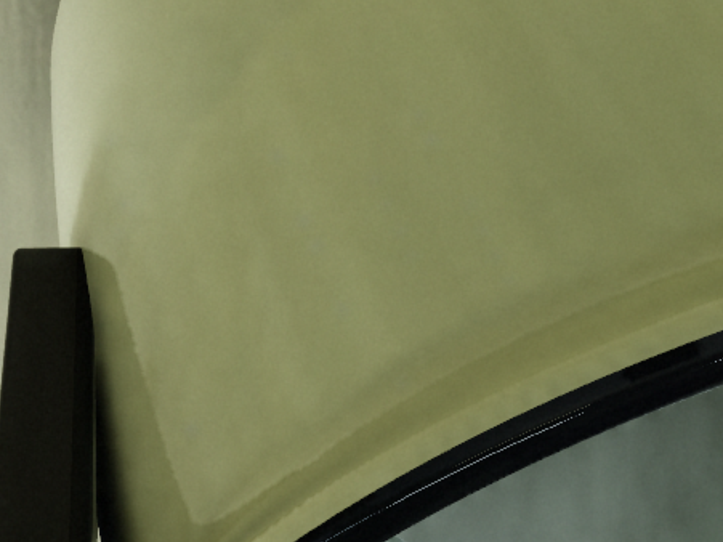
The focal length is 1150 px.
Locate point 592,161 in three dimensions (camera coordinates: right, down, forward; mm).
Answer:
(12, -6, 65)

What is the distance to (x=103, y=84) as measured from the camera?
97mm

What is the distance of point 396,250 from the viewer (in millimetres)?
67

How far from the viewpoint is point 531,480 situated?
148 mm

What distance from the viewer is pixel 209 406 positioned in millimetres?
72

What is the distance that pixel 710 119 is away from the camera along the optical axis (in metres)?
0.066

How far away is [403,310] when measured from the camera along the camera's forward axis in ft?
0.213

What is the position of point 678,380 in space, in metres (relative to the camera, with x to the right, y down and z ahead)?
(0.013, 0.004, 0.052)

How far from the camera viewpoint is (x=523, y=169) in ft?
0.218

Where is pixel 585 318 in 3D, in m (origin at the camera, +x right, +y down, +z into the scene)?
(0.010, 0.002, 0.059)

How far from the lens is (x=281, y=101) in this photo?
77 millimetres

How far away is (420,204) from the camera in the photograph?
0.222 feet
